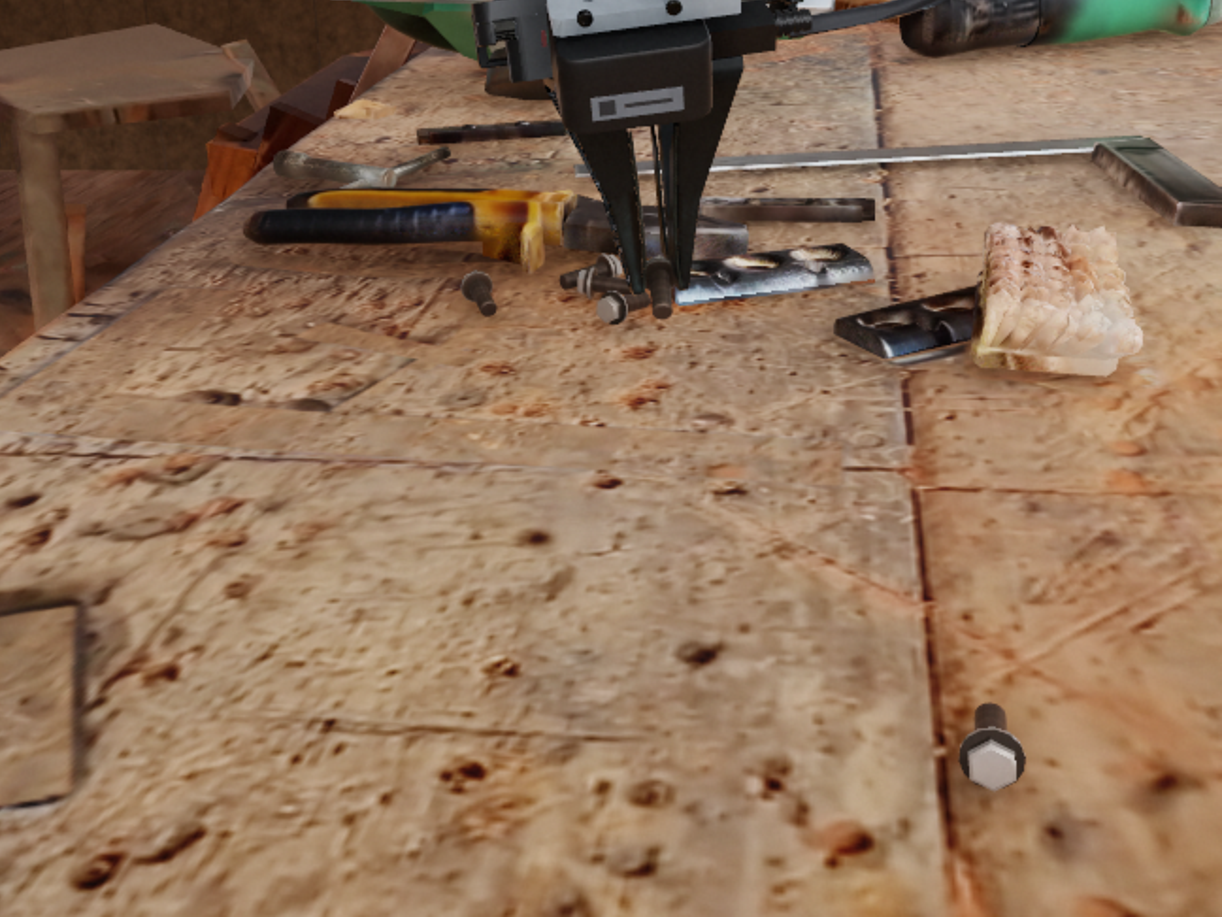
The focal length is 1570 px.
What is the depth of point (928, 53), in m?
1.080
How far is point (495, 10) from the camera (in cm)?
47.9
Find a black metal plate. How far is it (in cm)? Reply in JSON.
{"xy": [913, 327], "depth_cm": 57.3}
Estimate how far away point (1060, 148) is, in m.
0.807
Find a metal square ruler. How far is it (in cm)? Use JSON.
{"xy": [1153, 185], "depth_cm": 71.8}
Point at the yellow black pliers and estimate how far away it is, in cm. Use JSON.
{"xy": [385, 214], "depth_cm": 69.3}
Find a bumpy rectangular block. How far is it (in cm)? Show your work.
Location: (1053, 299)
Edge pixels: (975, 292), (1131, 303)
Span in pixels = √((1131 − 975)² + (303 − 292)²) = 156 px
Actual span ≈ 5.6 cm
Distance from the camera = focal length × actual span ÷ span in pixels = 1570 × 5.6 ÷ 156 = 56.4 cm
